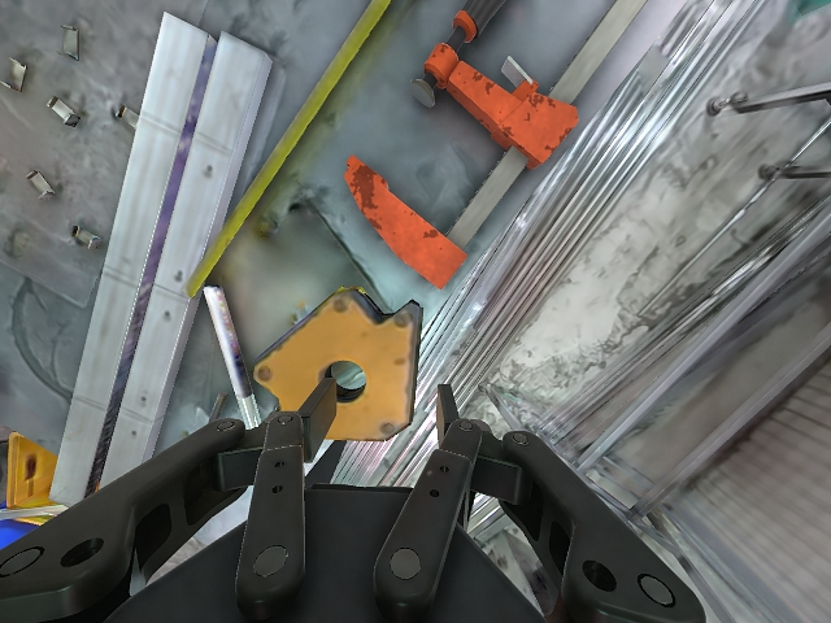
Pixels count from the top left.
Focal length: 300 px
The separation between the fingertips and the yellow-orange welding magnet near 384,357 measures 39 mm.
Depth aside, aligning with the orange bar clamp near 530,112 needs a move of 78 mm right and 151 mm up.
The long yellow strip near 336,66 lies roughly 189 mm from the fingertips.
Aiming the tool tip at the metal profile near 192,214 without moving forward requires 125 mm left and 98 mm up.
The camera sees the metal profile near 192,214 at a depth of 185 mm.
The surface at 183,65 lies roughly 220 mm from the fingertips.
